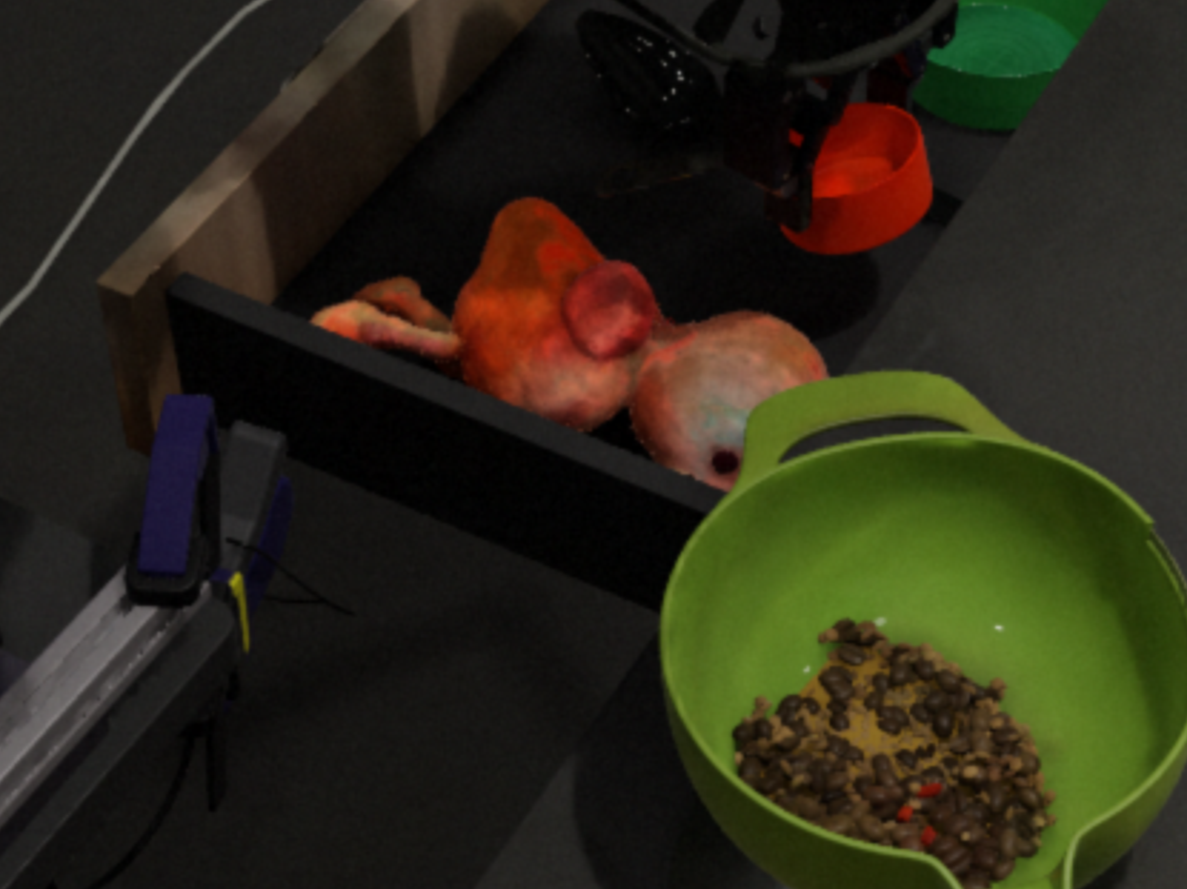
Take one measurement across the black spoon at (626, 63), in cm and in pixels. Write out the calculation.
Real size ≈ 7.9 cm
Opposite edges: (578, 31), (711, 119)
Size in the image = sqrt((711 - 578)^2 + (119 - 31)^2) = 159 px
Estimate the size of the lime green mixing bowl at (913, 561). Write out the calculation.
Real size ≈ 19.3 cm
Opposite edges: (700, 526), (1155, 814)
Size in the image = sqrt((1155 - 700)^2 + (814 - 526)^2) = 538 px
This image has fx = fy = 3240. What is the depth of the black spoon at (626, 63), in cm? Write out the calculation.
Depth = focal length * real size / size in the image = 3240 * 7.9 / 159 = 161.0 cm
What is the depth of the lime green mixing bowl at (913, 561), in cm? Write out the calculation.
Depth = focal length * real size / size in the image = 3240 * 19.3 / 538 = 116.2 cm
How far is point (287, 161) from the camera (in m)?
1.48
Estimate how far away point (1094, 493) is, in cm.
115.7
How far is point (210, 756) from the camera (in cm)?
147.4
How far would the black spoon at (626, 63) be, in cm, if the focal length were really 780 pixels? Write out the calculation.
Depth = focal length * real size / size in the image = 780 * 7.9 / 159 = 38.8 cm
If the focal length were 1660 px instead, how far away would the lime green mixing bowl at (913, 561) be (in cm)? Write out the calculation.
Depth = focal length * real size / size in the image = 1660 * 19.3 / 538 = 59.6 cm
